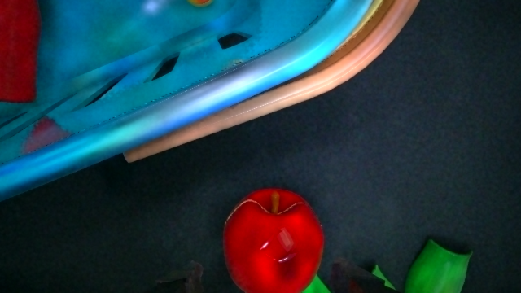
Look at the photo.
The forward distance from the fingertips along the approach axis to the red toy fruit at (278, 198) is 1.0 centimetres.
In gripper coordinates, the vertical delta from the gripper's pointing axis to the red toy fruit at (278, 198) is 3.5 centimetres up.
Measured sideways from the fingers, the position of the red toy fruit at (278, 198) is 0.6 centimetres right.
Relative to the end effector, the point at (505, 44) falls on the right.
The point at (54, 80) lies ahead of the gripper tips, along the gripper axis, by 4.0 centimetres.
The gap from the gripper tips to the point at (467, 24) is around 17.2 centimetres.
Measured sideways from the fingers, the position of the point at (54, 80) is 11.8 centimetres left.
